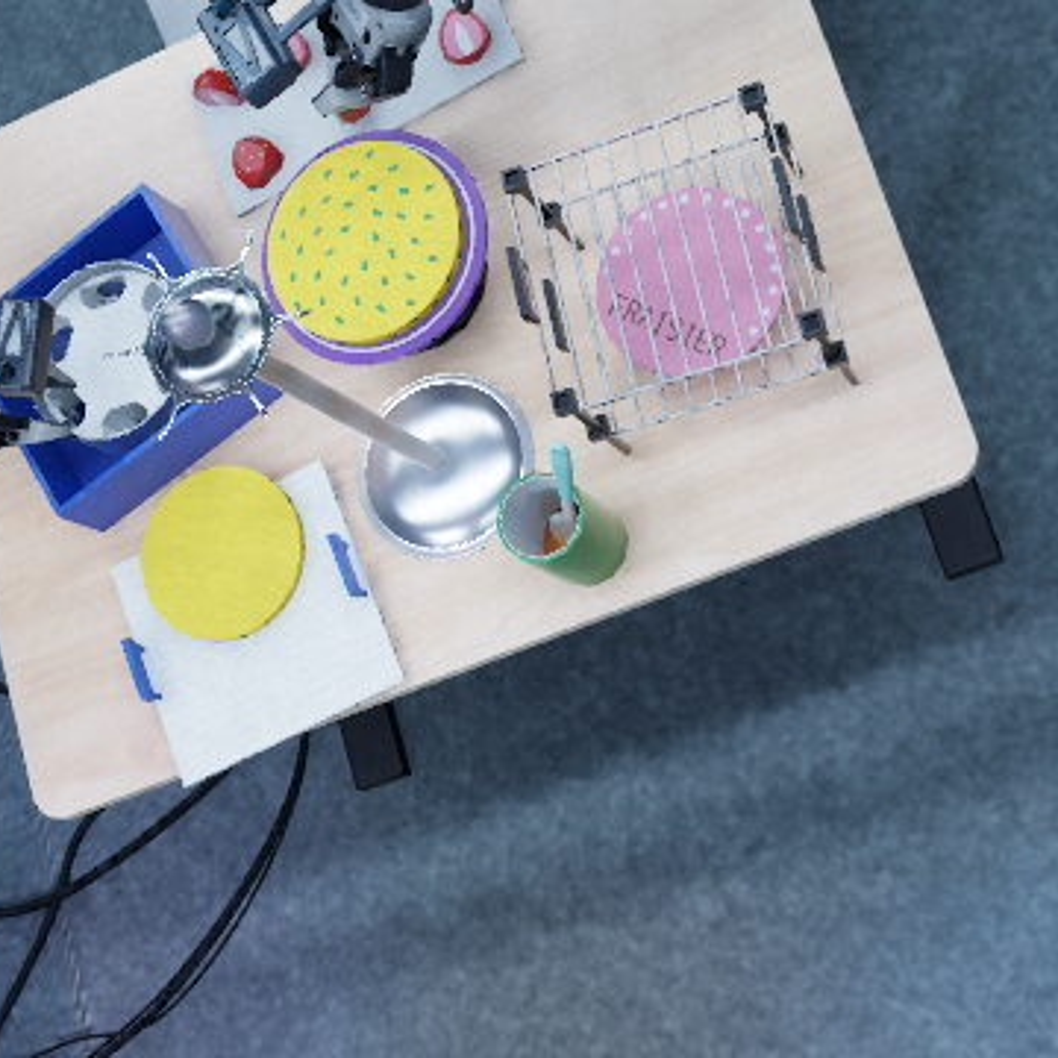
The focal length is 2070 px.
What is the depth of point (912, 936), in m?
2.007
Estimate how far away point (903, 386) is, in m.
1.492
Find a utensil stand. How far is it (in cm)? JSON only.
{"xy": [456, 424], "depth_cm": 158.6}
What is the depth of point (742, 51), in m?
1.582
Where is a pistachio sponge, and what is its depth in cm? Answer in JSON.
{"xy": [357, 283], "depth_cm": 154.5}
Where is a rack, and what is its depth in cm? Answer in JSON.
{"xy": [515, 186], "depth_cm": 144.8}
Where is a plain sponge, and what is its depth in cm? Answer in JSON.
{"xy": [230, 589], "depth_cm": 162.1}
